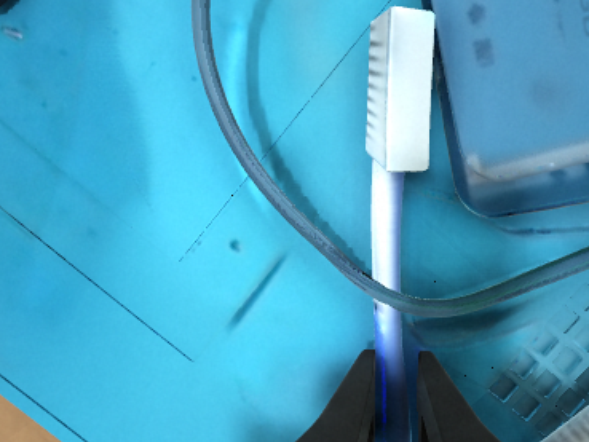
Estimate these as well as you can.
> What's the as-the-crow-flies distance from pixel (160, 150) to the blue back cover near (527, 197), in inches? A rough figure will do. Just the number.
4
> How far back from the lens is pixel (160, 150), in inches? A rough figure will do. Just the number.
5
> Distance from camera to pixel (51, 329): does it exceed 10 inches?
no
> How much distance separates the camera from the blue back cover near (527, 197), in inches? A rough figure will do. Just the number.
4
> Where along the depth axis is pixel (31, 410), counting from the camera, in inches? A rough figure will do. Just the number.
5
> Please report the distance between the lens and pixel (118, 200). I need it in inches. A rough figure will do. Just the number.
5
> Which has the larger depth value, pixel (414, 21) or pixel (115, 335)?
pixel (115, 335)
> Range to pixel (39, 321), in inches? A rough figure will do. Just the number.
5
